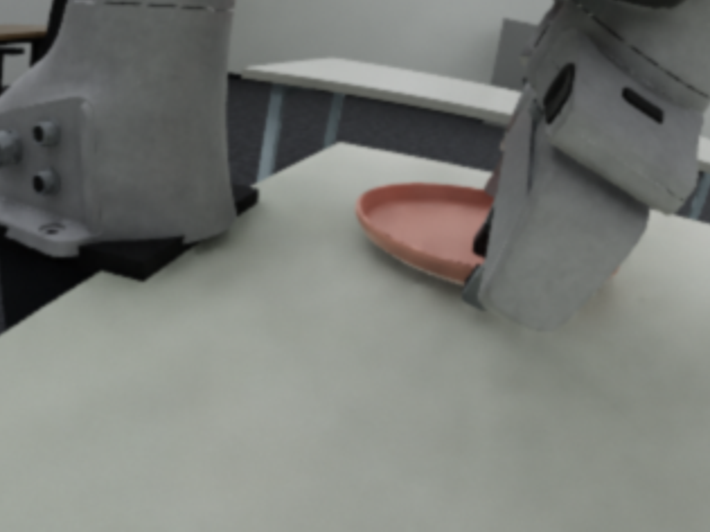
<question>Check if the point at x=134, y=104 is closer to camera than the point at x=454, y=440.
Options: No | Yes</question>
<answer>No</answer>
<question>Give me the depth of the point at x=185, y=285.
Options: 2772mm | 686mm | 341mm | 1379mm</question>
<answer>341mm</answer>
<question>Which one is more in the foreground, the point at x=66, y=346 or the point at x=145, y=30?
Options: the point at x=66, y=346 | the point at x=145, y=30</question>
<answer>the point at x=66, y=346</answer>
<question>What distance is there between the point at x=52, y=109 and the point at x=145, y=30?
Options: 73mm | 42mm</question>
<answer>73mm</answer>
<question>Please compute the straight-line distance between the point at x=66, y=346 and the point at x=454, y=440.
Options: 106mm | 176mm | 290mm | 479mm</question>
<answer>176mm</answer>
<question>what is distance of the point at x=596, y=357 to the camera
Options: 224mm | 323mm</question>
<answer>323mm</answer>
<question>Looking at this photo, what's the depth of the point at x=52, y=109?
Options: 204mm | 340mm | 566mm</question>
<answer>340mm</answer>
